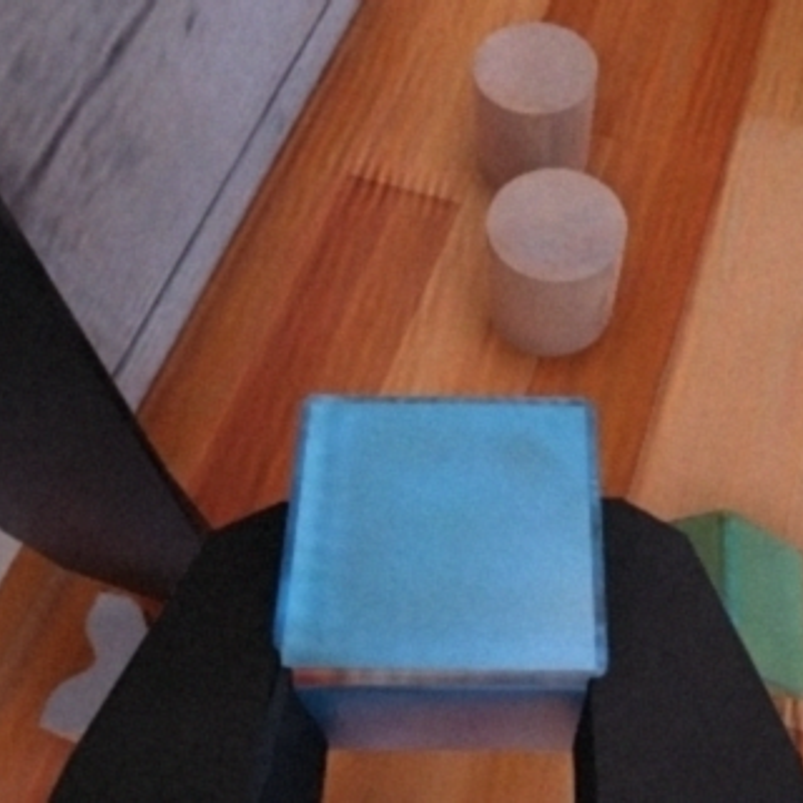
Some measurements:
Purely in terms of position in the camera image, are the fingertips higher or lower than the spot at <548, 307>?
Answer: lower
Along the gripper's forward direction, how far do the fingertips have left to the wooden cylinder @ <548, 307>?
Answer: 3.9 inches
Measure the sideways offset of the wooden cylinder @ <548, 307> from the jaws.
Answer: right 0.6 inches
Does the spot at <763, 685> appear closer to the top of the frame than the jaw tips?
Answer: no
